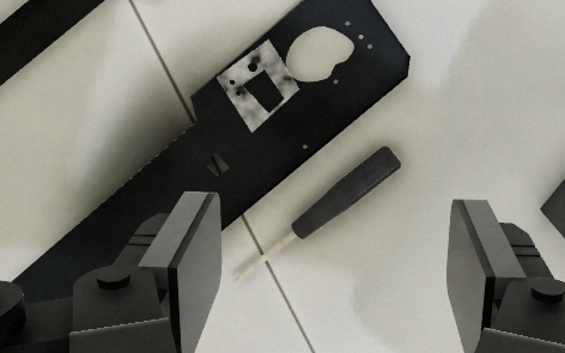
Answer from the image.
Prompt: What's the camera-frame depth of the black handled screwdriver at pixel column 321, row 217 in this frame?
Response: 46.3 centimeters

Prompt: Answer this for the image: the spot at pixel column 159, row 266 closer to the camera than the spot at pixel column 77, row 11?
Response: yep

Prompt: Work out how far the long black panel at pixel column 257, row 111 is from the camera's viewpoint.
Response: 45.1 centimeters

